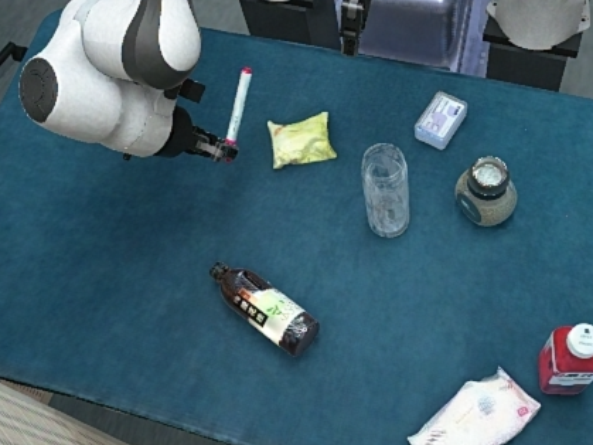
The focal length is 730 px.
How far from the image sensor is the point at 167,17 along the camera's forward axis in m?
0.81

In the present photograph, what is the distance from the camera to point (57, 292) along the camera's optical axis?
4.014 feet

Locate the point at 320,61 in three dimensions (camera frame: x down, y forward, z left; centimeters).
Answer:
(-29.7, 135.0, -4.5)

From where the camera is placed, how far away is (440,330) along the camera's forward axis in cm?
109.1

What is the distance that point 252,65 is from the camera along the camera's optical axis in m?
1.37

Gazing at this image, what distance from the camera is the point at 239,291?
1104 millimetres

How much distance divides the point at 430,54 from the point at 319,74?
275 millimetres

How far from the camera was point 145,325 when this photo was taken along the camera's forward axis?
1173mm

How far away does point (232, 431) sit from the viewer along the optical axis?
107.7 centimetres

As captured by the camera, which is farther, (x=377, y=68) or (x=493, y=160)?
(x=377, y=68)

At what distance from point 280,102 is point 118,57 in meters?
0.52

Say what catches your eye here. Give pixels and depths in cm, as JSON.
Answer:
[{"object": "yellow green snack bag", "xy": [303, 148], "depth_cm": 124.9}, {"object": "clear bottle", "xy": [388, 169], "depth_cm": 109.6}, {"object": "red juice bottle", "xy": [556, 355], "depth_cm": 90.8}, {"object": "dark brown drink bottle", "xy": [248, 303], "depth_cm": 109.6}, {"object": "white marker", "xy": [231, 131], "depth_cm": 111.2}]

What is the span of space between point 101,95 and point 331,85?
1.807 feet

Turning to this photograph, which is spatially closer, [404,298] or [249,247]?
[404,298]

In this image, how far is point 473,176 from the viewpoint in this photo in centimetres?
108.7

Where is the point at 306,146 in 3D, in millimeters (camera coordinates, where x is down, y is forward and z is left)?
(-129, 1249, -17)

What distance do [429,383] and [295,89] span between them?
1.906 ft

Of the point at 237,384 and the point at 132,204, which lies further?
the point at 132,204
